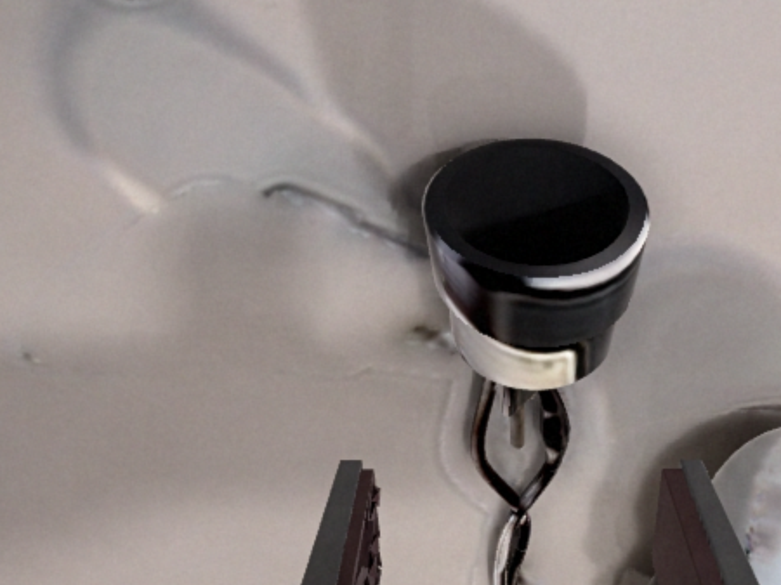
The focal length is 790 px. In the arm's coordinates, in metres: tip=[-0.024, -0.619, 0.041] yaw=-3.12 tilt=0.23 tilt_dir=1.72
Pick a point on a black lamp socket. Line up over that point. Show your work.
Black lamp socket: pixel (498, 224)
Where the gripper would land: (507, 361)
Error right in the picture ≈ -0.001 m
Error up in the picture ≈ 0.012 m
Picture right, in the arm's axes = (cos(yaw), sin(yaw)) = (cos(-3.12), sin(-3.12)) = (-1.000, -0.022)
Picture up, in the arm's axes = (-sin(yaw), cos(yaw)) = (0.022, -1.000)
Move = error right · picture right + error up · picture up = -0.001 · (-1.000, -0.022) + 0.012 · (0.022, -1.000) = (0.001, -0.012) m
Target = tip + move = (-0.024, -0.619) + (0.001, -0.012) = (-0.023, -0.631) m
Distance to move = √(0.001² + (-0.012)²) = 0.012 m
Lined up before moving (within 0.02 m)? 0.012 < 0.02, so yes
